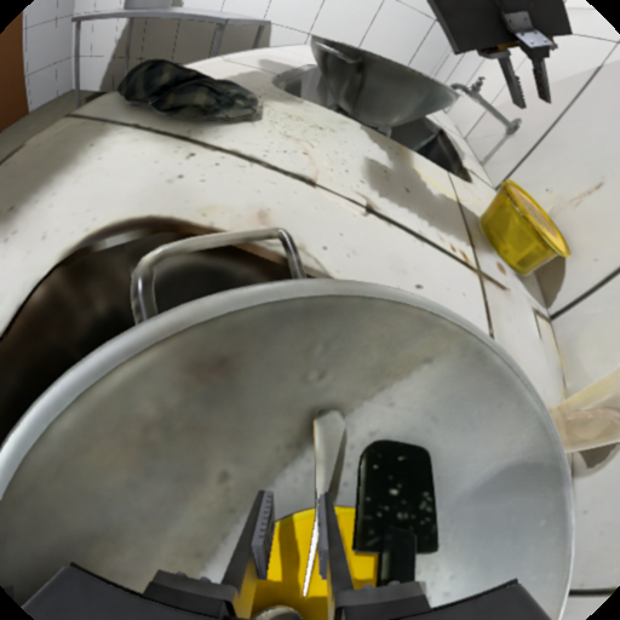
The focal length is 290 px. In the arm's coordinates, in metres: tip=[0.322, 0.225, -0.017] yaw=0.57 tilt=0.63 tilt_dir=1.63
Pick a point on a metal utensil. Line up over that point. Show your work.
Metal utensil: pixel (332, 425)
Spot straight below the gripper: (269, 497)
Gap right in the picture ≈ 0.026 m
Gap up in the picture ≈ 0.048 m
Picture right, in the arm's axes = (cos(yaw), sin(yaw)) = (cos(0.57), sin(0.57)) = (0.842, 0.540)
Picture up, in the arm's axes = (-sin(yaw), cos(yaw)) = (-0.540, 0.842)
Move = gap right × picture right + gap up × picture up = 0.026 × (0.842, 0.540) + 0.048 × (-0.540, 0.842) = (-0.004, 0.054) m
Target = tip + move = (0.322, 0.225) + (-0.004, 0.054) = (0.318, 0.279) m
Length of the move = √((-0.004)² + 0.054²) = 0.054 m
Already lined up (within 0.02 m)? 0.054 ≥ 0.02, so no
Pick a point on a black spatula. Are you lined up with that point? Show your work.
Black spatula: pixel (394, 471)
Spot straight below the gripper: (269, 497)
Gap right in the picture ≈ 0.070 m
Gap up in the picture ≈ 0.017 m
Picture right, in the arm's axes = (cos(yaw), sin(yaw)) = (cos(0.57), sin(0.57)) = (0.842, 0.540)
Picture up, in the arm's axes = (-sin(yaw), cos(yaw)) = (-0.540, 0.842)
Move = gap right × picture right + gap up × picture up = 0.070 × (0.842, 0.540) + 0.017 × (-0.540, 0.842) = (0.050, 0.052) m
Target = tip + move = (0.322, 0.225) + (0.050, 0.052) = (0.372, 0.277) m
Length of the move = √(0.050² + 0.052²) = 0.072 m
Lined up (within 0.02 m)? 0.072 ≥ 0.02, so no
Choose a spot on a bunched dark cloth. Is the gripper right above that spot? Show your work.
Bunched dark cloth: pixel (167, 86)
Spot straight below the gripper: (269, 497)
Gap right in the picture ≈ -0.160 m
Gap up in the picture ≈ 0.315 m
Picture right, in the arm's axes = (cos(yaw), sin(yaw)) = (cos(0.57), sin(0.57)) = (0.842, 0.540)
Picture up, in the arm's axes = (-sin(yaw), cos(yaw)) = (-0.540, 0.842)
Move = gap right × picture right + gap up × picture up = -0.160 × (0.842, 0.540) + 0.315 × (-0.540, 0.842) = (-0.305, 0.179) m
Target = tip + move = (0.322, 0.225) + (-0.305, 0.179) = (0.017, 0.404) m
Length of the move = √((-0.305)² + 0.179²) = 0.354 m
Lined up (within 0.02 m)? 0.354 ≥ 0.02, so no
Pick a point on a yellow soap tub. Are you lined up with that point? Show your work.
Yellow soap tub: pixel (493, 224)
Spot straight below the gripper: (269, 497)
Gap right in the picture ≈ 0.225 m
Gap up in the picture ≈ 0.258 m
Picture right, in the arm's axes = (cos(yaw), sin(yaw)) = (cos(0.57), sin(0.57)) = (0.842, 0.540)
Picture up, in the arm's axes = (-sin(yaw), cos(yaw)) = (-0.540, 0.842)
Move = gap right × picture right + gap up × picture up = 0.225 × (0.842, 0.540) + 0.258 × (-0.540, 0.842) = (0.050, 0.339) m
Target = tip + move = (0.322, 0.225) + (0.050, 0.339) = (0.372, 0.564) m
Length of the move = √(0.050² + 0.339²) = 0.343 m
Lined up (within 0.02 m)? 0.343 ≥ 0.02, so no
